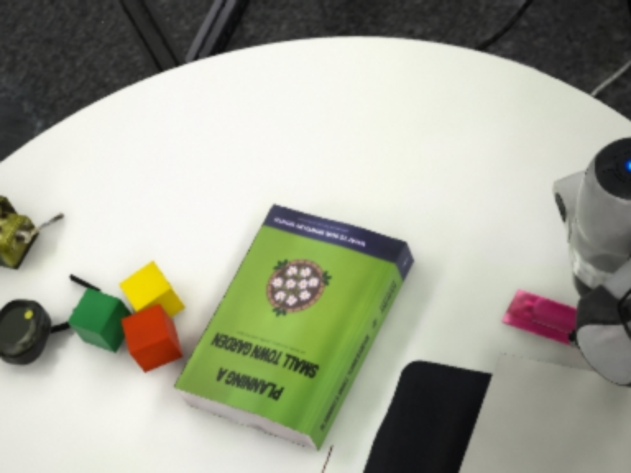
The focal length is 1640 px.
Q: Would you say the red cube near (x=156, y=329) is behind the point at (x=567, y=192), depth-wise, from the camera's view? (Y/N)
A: Y
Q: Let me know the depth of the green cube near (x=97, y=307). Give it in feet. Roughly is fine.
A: 6
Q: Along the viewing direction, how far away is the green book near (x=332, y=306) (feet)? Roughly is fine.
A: 6
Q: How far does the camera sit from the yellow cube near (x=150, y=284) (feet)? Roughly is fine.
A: 6
